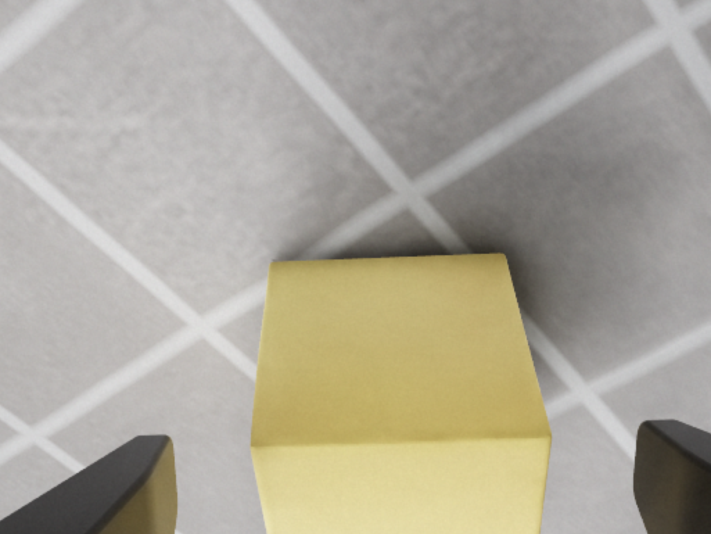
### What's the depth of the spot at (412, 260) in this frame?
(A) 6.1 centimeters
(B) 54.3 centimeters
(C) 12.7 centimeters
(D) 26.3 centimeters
(C) 12.7 centimeters

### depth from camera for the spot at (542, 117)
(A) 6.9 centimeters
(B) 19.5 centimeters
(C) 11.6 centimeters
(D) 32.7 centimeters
(C) 11.6 centimeters

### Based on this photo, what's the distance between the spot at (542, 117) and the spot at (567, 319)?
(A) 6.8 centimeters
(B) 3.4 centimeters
(B) 3.4 centimeters

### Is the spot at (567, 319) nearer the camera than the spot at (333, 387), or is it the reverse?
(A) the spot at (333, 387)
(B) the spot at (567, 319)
(A) the spot at (333, 387)

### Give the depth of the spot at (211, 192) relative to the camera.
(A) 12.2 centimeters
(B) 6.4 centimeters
(A) 12.2 centimeters

